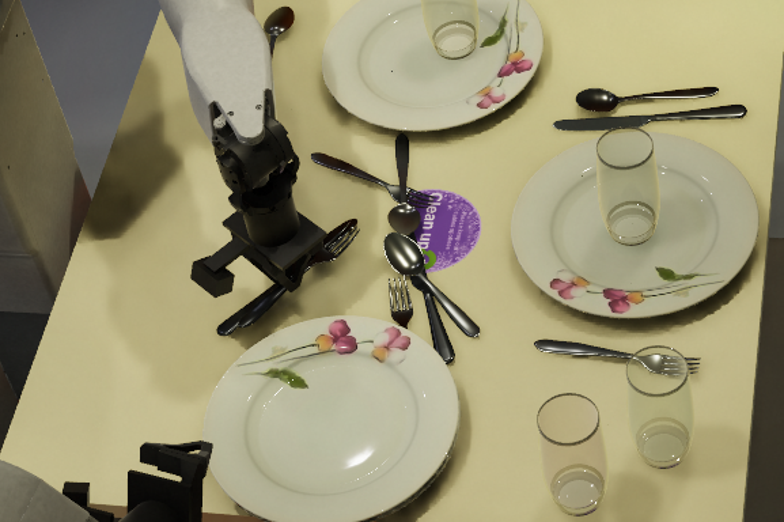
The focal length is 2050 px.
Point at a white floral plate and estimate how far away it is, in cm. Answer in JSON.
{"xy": [367, 60], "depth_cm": 252.7}
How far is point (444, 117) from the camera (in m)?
2.424
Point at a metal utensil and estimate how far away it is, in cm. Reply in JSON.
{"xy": [324, 254], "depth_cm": 231.9}
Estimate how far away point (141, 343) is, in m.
2.302
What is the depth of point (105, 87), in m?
3.726
